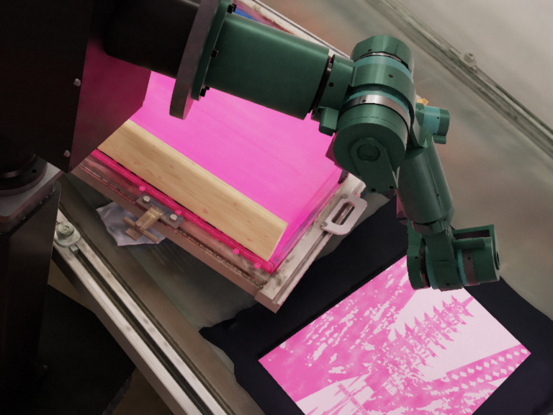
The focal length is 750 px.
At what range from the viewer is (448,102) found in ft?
6.491

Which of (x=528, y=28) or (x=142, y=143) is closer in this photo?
(x=142, y=143)

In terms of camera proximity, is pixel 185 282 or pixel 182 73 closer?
pixel 182 73

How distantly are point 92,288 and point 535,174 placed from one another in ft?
3.868

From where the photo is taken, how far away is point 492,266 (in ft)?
3.331

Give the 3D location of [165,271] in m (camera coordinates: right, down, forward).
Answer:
(-0.201, 0.117, 1.356)

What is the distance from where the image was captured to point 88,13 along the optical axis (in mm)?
704

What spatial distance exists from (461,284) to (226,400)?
0.441 meters

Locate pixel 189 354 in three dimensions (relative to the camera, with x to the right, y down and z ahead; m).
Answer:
(-0.147, 0.248, 1.263)

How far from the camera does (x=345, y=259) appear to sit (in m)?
1.505

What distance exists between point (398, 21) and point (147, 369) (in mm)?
1367

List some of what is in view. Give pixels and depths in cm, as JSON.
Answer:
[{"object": "wooden squeegee", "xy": [135, 143], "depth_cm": 128.4}, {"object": "grey metal rail", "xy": [428, 37], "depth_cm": 211.0}]

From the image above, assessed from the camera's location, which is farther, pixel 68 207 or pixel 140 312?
pixel 68 207

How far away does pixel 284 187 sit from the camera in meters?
1.465

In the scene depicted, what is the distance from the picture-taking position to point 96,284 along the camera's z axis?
1.258m

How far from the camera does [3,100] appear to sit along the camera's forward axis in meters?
0.835

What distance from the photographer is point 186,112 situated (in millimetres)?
809

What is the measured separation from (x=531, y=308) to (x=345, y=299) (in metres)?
0.432
